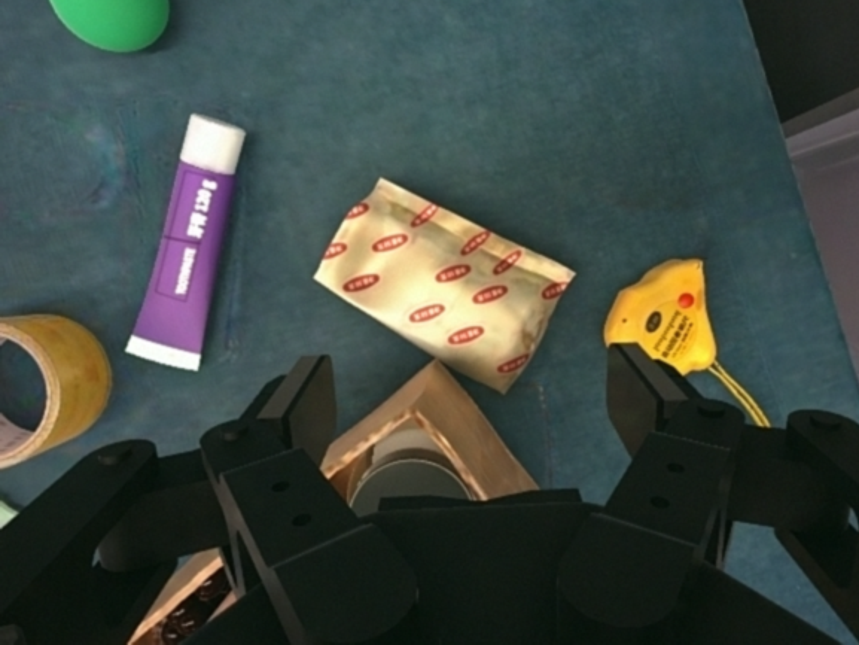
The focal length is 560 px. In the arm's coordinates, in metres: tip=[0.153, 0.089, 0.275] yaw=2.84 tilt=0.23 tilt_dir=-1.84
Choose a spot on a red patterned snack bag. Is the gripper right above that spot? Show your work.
Red patterned snack bag: at (477, 321)
Spot straight below the gripper: (468, 317)
Offset right in the picture ≈ 0.005 m
Offset up in the picture ≈ -0.004 m
Picture right, in the arm's axes = (cos(yaw), sin(yaw)) = (cos(2.84), sin(2.84)) = (-0.955, 0.297)
Picture up, in the arm's axes = (-sin(yaw), cos(yaw)) = (-0.297, -0.955)
Move = offset right · picture right + offset up · picture up = 0.005 · (-0.955, 0.297) + (-0.004) · (-0.297, -0.955) = (-0.004, 0.005) m
Target = tip + move = (0.153, 0.089) + (-0.004, 0.005) = (0.149, 0.094) m
Length of the move = √((-0.004)² + 0.005²) = 0.006 m
Lined up (within 0.02 m)? 0.006 < 0.02, so yes
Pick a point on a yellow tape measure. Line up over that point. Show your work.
Yellow tape measure: at (661, 328)
Spot straight below the gripper: (468, 317)
Offset right in the picture ≈ 0.124 m
Offset up in the picture ≈ -0.012 m
Picture right, in the arm's axes = (cos(yaw), sin(yaw)) = (cos(2.84), sin(2.84)) = (-0.955, 0.297)
Picture up, in the arm's axes = (-sin(yaw), cos(yaw)) = (-0.297, -0.955)
Move = offset right · picture right + offset up · picture up = 0.124 · (-0.955, 0.297) + (-0.012) · (-0.297, -0.955) = (-0.115, 0.048) m
Target = tip + move = (0.153, 0.089) + (-0.115, 0.048) = (0.038, 0.137) m
Length of the move = √((-0.115)² + 0.048²) = 0.125 m
Lined up to begin with (within 0.02 m)? 0.125 ≥ 0.02, so no
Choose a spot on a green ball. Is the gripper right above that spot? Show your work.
Green ball: at (99, 0)
Spot straight below the gripper: (468, 317)
Offset right in the picture ≈ -0.208 m
Offset up in the picture ≈ 0.195 m
Picture right, in the arm's axes = (cos(yaw), sin(yaw)) = (cos(2.84), sin(2.84)) = (-0.955, 0.297)
Picture up, in the arm's axes = (-sin(yaw), cos(yaw)) = (-0.297, -0.955)
Move = offset right · picture right + offset up · picture up = -0.208 · (-0.955, 0.297) + 0.195 · (-0.297, -0.955) = (0.141, -0.248) m
Target = tip + move = (0.153, 0.089) + (0.141, -0.248) = (0.294, -0.159) m
Length of the move = √(0.141² + (-0.248)²) = 0.285 m
Lined up (within 0.02 m)? 0.285 ≥ 0.02, so no
